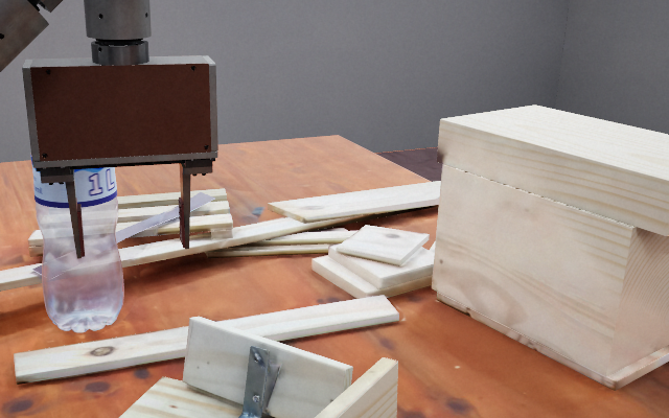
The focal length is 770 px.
(1) At what distance from the camera does the flat purple-grey strip at 136,227 appear (millimeters)?
Solution: about 976 mm
(2) How far is point 200,364 from where the picture was taken (millimeters)?
Solution: about 682 mm
(3) Depth reading at the large wooden box at 555,185 (millimeters)?
Solution: about 754 mm
(4) What is the Euclidean distance between the flat purple-grey strip at 136,227 and the large wooden box at 555,185 (millimeters)?
Solution: about 519 mm
(5) Who's closer to the camera, the long pine strip at 137,349 or the small wooden block at 376,242?
Solution: the long pine strip
(6) By what amount is point 390,181 deeper than point 630,394 (millimeters)?
Solution: about 635 mm
(7) how far away is the long pine strip at 137,349 from the small wooden block at 376,242
(Unit: millimeters)
Solution: about 344 mm
